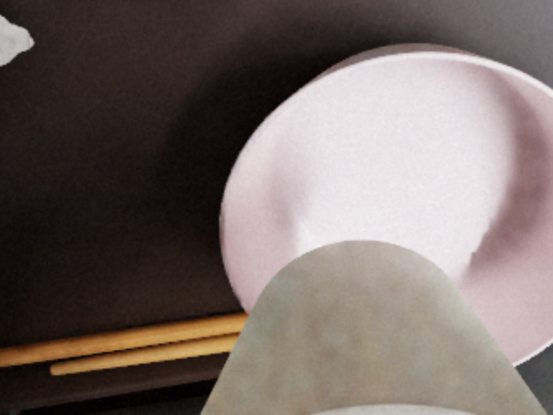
range to point (374, 168): 243 millimetres
range to point (540, 346): 219 millimetres
range to point (115, 259): 278 millimetres
range to point (138, 371): 293 millimetres
range to point (223, 414): 104 millimetres
range to point (477, 380): 98 millimetres
sensor-to-point (505, 166) distance: 237 millimetres
